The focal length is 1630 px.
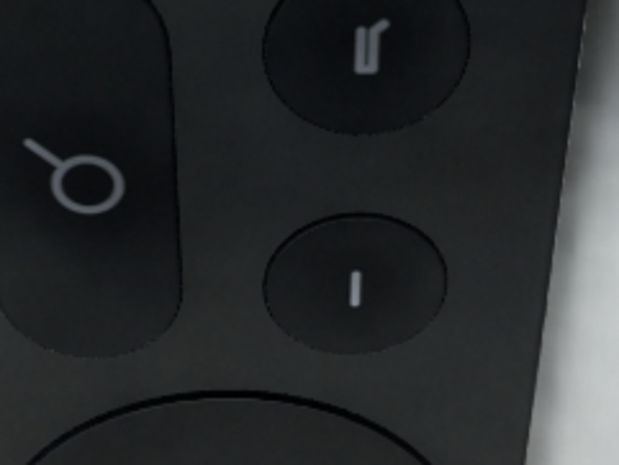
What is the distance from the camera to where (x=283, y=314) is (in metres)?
0.117

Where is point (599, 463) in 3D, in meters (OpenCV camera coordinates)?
(0.025, 0.020, 0.140)

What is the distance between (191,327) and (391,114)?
2.3cm

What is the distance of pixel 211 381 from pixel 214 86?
26 mm

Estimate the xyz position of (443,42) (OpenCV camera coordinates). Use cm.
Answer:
(0.8, -1.2, 10.4)

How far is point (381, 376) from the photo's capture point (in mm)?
122

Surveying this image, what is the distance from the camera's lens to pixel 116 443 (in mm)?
124

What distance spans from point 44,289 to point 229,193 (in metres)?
0.015

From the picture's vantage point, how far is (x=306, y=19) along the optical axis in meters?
0.102

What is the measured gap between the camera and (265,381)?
0.122m

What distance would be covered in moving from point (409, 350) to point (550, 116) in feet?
0.073

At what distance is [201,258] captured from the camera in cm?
11.4

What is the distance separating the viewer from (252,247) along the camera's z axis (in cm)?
11.4

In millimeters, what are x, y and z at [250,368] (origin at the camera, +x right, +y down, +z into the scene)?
(-4, 10, 121)

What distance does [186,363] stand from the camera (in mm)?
120

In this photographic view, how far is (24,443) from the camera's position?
0.408ft

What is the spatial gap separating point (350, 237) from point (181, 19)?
0.068 feet
